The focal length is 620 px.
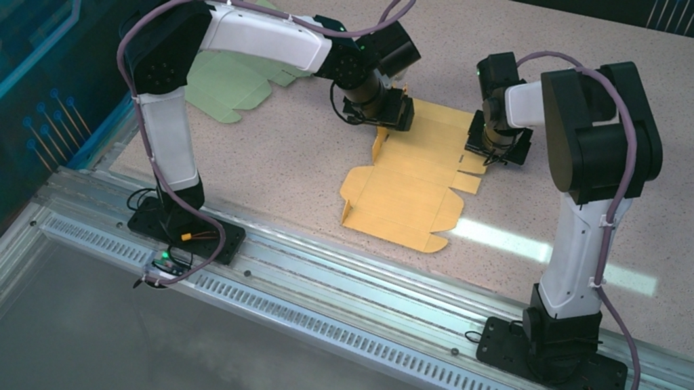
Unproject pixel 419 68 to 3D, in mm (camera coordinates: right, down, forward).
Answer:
(147, -259, 1266)

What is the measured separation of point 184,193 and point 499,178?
21.22 inches

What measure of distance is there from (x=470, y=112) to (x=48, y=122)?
2.551 feet

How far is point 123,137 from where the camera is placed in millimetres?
1274

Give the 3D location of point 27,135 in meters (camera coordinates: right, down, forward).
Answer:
(-0.557, -0.105, 1.083)

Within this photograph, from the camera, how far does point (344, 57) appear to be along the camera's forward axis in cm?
83.8

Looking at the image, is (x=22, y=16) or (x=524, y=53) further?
(x=524, y=53)

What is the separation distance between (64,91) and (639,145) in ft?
3.18

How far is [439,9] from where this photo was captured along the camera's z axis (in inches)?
53.90

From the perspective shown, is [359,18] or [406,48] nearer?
[406,48]

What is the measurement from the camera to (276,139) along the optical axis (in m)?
1.18

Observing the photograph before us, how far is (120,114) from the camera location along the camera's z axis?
1.30 m

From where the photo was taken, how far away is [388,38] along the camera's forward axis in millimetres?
884

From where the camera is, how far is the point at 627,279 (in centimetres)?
96.6

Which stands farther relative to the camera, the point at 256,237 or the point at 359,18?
the point at 359,18

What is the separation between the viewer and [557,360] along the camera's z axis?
2.668ft

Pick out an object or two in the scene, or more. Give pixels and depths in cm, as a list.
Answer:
- yellow cardboard box (413, 198): 107.7 cm

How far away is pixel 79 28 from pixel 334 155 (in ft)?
1.69
